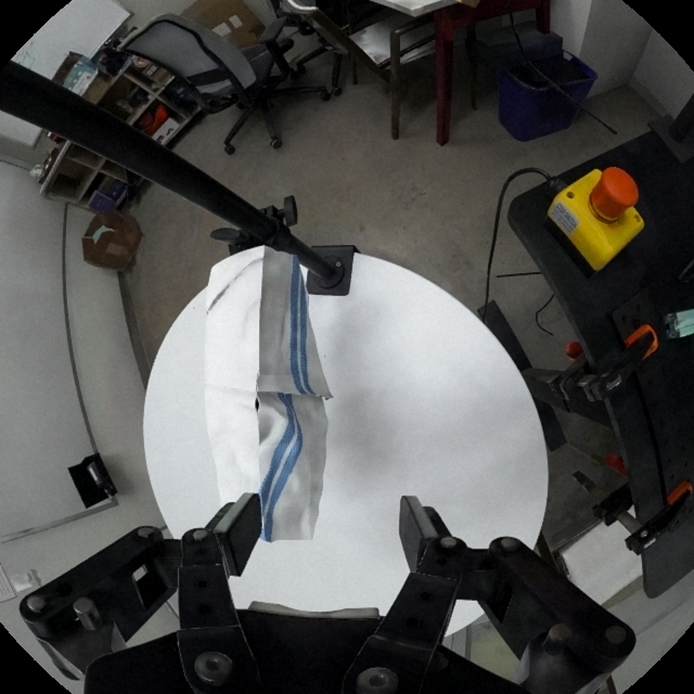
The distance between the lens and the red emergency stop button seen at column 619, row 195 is 14.8 cm.
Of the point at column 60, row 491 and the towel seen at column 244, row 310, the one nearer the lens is the towel seen at column 244, row 310.
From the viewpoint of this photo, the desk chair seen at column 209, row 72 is 88.1 cm away.
